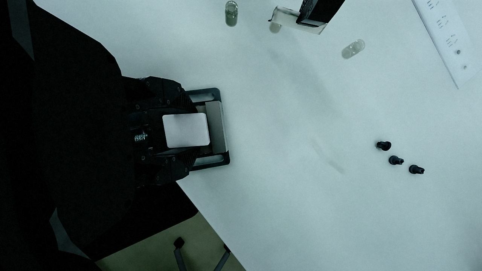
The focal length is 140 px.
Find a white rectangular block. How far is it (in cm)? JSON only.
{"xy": [174, 124], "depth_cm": 18.6}
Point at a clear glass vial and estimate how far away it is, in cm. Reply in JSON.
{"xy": [353, 51], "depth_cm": 24.8}
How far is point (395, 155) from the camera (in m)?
0.291
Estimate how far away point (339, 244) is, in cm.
28.9
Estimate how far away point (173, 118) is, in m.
0.186
